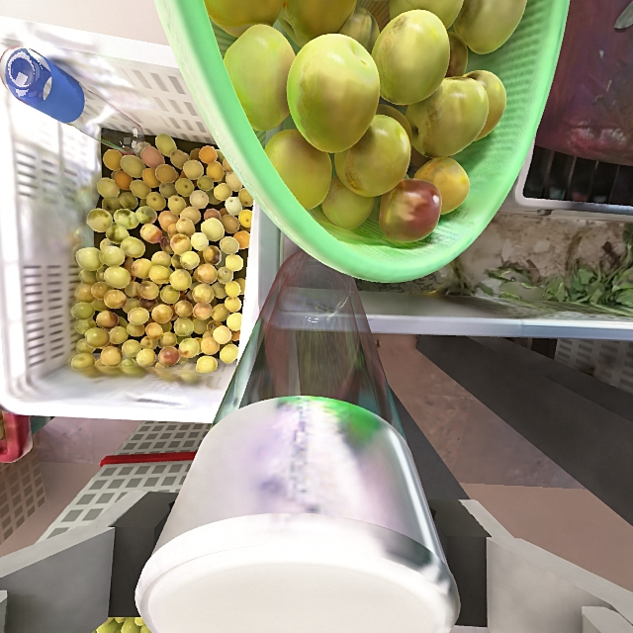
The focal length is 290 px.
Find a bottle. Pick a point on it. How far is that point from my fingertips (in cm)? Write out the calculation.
Where the fingertips would meet: at (303, 519), depth: about 7.9 cm
Bottle: at (26, 73), depth: about 33.1 cm
Ahead = object depth - fingertip depth = 33.1 - 7.9 = 25.2 cm
Right of the fingertips: about -33.2 cm
Down from the fingertips: about -33.6 cm
Straight-line distance = sqrt(ahead^2 + right^2 + down^2) = sqrt(25.2^2 + (-33.2)^2 + (-33.6)^2) = 53.5 cm
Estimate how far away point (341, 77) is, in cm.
12.7
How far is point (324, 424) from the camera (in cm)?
6.3
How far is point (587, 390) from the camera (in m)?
0.536
